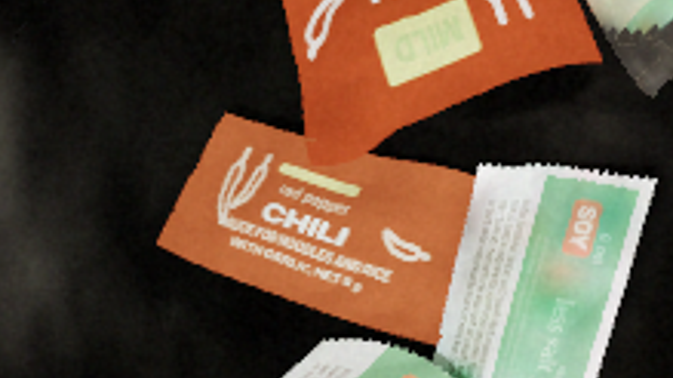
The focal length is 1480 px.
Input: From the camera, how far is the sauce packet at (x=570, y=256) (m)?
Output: 0.345
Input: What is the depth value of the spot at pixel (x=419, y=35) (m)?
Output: 0.372
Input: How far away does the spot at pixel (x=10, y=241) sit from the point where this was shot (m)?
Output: 0.408
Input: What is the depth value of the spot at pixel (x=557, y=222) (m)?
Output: 0.349
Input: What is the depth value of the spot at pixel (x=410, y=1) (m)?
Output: 0.375
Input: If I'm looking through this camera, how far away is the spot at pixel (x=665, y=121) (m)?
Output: 0.347
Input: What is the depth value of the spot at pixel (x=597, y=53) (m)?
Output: 0.355
